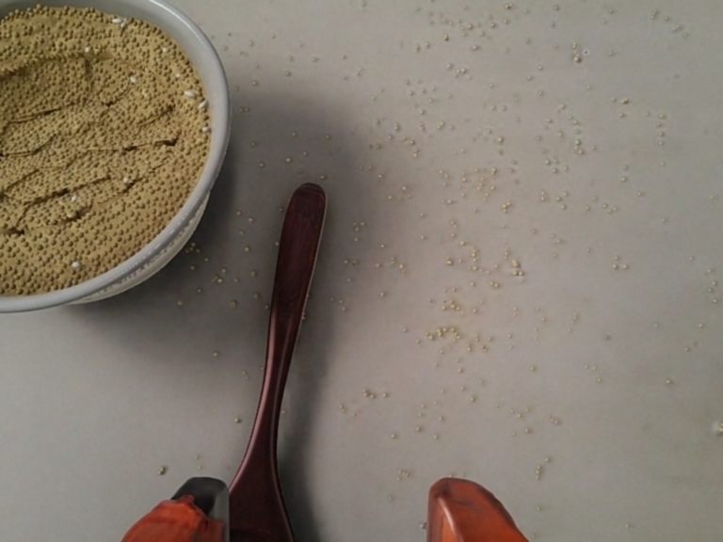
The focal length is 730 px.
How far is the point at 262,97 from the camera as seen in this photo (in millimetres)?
305

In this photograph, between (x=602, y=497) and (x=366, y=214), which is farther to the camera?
(x=366, y=214)

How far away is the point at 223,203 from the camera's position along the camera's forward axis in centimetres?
28.8

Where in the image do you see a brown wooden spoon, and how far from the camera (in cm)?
(265, 520), 23.3 cm

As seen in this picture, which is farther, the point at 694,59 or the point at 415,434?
the point at 694,59

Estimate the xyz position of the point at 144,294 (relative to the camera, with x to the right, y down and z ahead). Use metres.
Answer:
(-0.082, 0.009, 0.275)

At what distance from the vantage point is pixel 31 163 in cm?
25.4

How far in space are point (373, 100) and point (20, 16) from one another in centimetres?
13.5

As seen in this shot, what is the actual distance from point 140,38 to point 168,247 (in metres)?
0.081

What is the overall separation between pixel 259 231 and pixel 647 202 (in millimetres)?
148

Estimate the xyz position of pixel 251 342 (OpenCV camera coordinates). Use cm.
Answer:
(-4.0, 2.6, 26.6)

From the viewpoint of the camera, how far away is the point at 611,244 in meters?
0.272

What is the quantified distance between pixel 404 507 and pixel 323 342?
63mm

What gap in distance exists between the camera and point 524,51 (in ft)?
1.001

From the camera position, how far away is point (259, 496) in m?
0.236

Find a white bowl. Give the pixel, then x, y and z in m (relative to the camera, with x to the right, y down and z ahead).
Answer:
[149, 264], at (-0.070, -0.002, 0.240)

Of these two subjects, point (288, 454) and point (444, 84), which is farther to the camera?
point (444, 84)

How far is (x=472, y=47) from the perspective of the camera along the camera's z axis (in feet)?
1.008

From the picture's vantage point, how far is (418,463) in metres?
0.247
